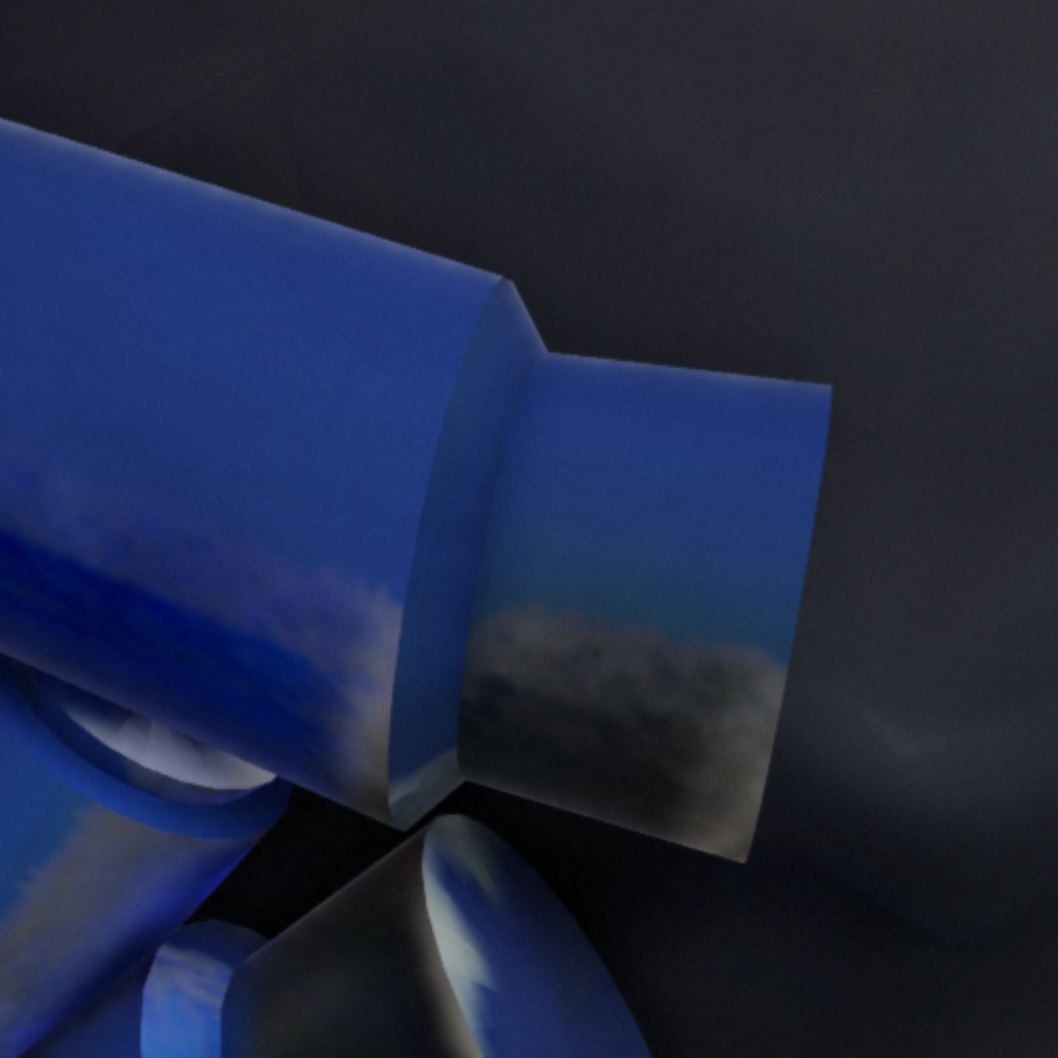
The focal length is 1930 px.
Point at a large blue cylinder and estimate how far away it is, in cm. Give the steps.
Location: (469, 513)
Opposite edges: (140, 714), (299, 212)
Apparent span = √((299 - 140)² + (714 - 212)²) = 527 px
Physical span ≈ 7.2 cm
Depth = focal length · physical span / apparent span = 1930 · 7.2 / 527 = 26.4 cm
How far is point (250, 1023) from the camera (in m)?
0.274
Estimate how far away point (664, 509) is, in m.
0.246
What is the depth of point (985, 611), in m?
0.310
